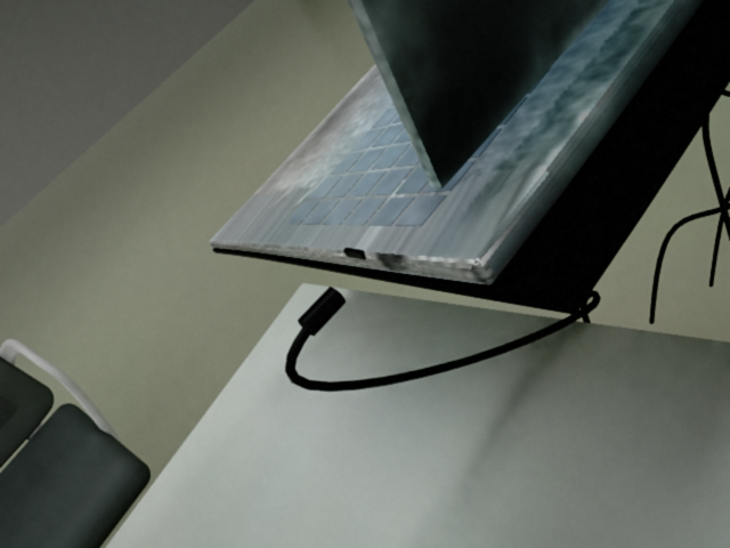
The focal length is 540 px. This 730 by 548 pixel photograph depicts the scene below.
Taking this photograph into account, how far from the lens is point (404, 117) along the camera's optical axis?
6.59 inches

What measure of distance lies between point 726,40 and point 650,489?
18.9 cm

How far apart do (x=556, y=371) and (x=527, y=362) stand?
0.063ft

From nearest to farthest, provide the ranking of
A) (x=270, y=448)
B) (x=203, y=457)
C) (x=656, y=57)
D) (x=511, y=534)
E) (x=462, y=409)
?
(x=656, y=57)
(x=511, y=534)
(x=462, y=409)
(x=270, y=448)
(x=203, y=457)

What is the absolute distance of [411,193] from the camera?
0.24 metres

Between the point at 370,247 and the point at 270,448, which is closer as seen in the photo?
the point at 370,247

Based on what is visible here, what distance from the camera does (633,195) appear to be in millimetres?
180

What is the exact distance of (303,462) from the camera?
36.3cm

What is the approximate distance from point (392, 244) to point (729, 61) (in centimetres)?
13.9

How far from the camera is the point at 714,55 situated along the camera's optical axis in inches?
7.92

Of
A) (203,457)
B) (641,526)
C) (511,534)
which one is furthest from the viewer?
(203,457)

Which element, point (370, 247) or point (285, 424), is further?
point (285, 424)

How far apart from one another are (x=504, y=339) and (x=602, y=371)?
66mm

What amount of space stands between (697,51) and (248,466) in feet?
1.18

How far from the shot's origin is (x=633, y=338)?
0.974ft

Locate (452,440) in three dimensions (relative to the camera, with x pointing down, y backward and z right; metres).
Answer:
(0.097, -0.314, 0.051)

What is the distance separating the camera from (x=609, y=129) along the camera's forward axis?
207 millimetres

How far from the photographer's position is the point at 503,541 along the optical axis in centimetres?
26.0

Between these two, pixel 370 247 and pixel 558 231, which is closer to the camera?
pixel 558 231

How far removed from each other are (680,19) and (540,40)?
0.07m

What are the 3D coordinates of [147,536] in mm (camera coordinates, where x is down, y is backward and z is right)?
(193, -396, -160)

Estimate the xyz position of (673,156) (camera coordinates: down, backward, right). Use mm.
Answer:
(-39, -181, 104)

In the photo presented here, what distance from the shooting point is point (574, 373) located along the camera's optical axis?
0.30 m
